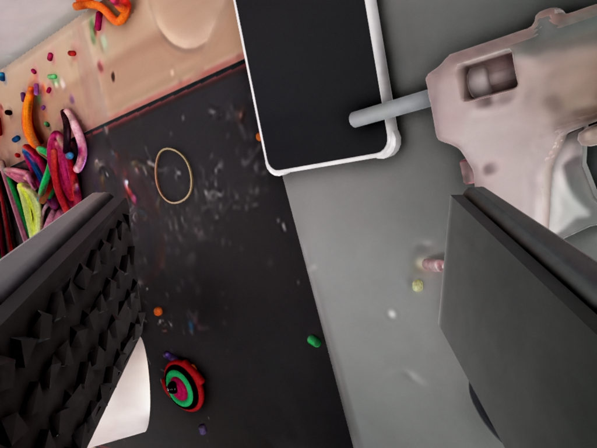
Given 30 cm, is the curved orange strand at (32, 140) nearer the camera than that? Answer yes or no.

no

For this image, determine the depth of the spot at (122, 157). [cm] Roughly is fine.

Close to 39 cm.

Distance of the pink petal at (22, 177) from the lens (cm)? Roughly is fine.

I'd estimate 48 cm.

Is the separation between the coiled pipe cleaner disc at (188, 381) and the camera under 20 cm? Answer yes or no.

no

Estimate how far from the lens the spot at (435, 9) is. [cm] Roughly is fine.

The spot at (435, 9) sits about 22 cm away.

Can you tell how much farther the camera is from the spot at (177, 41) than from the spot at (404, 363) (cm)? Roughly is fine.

It's 7 cm farther away.

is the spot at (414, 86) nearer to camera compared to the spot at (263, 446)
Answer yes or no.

yes

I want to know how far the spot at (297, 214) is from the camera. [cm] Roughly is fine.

The camera is 29 cm from the spot at (297, 214).

